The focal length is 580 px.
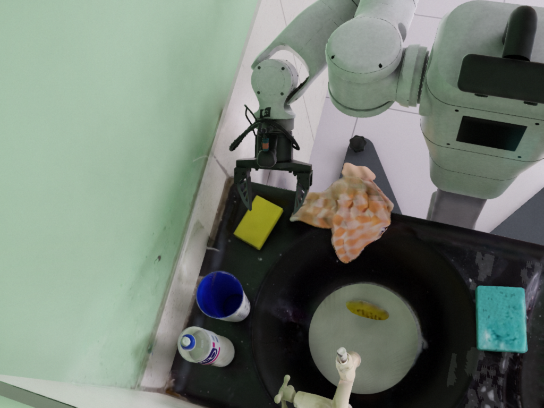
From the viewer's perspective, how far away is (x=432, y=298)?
1328 millimetres

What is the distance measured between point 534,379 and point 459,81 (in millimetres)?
778

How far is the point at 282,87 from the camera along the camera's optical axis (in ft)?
3.475

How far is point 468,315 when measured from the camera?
4.004ft

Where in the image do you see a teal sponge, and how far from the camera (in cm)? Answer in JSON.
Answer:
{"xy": [508, 317], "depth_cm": 116.0}

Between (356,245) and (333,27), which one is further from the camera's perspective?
(356,245)

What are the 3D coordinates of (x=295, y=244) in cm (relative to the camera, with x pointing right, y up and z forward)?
(5.2, -9.2, 131.4)

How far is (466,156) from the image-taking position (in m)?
0.960

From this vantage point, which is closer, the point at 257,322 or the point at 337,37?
the point at 337,37

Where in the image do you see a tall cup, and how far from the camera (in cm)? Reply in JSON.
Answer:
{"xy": [223, 295], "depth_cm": 126.7}

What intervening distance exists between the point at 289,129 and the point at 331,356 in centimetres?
57.6

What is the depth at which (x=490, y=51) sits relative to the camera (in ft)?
2.613

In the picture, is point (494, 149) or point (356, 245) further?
point (356, 245)

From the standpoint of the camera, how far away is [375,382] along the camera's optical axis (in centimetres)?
133.6

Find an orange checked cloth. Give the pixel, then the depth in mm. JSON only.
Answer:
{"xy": [347, 200], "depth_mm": 1292}

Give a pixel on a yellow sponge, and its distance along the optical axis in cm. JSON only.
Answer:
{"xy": [256, 235], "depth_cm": 131.1}

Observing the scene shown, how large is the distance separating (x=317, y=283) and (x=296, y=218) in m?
0.189

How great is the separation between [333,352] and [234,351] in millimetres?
263

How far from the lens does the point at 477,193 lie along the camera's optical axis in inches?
44.08

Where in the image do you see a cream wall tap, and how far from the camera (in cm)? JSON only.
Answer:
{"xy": [344, 364], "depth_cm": 89.9}

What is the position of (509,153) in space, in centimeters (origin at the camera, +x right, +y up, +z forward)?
(36.8, 7.8, 90.4)

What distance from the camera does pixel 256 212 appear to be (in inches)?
52.33

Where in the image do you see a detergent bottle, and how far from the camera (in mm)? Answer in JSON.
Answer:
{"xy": [218, 345], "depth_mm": 1128}
